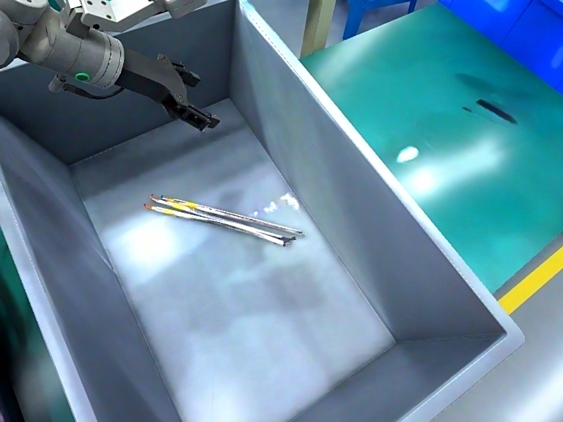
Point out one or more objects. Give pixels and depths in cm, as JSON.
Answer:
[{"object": "white rods", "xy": [259, 235], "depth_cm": 71.4}]

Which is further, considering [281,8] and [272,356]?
[281,8]

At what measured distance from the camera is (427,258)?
1.662ft

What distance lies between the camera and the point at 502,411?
115.6 cm

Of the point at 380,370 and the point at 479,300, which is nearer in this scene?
the point at 479,300

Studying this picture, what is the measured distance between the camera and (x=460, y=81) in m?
0.956

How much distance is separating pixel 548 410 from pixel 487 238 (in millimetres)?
732

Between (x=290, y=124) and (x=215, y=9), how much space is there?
21.5 centimetres

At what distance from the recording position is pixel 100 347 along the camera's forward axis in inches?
18.45

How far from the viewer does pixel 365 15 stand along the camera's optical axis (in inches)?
74.98

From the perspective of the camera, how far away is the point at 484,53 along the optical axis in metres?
1.010

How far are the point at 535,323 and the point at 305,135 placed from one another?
1.068m

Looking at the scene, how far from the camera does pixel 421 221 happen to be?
0.496 metres

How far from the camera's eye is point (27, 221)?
18.88 inches

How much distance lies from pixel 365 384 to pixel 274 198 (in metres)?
0.343

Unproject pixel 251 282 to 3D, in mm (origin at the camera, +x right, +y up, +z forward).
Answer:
(-47, -114, 681)

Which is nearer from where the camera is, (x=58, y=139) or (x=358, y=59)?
(x=58, y=139)

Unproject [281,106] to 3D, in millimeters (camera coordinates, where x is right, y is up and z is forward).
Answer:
(1, 166, 680)
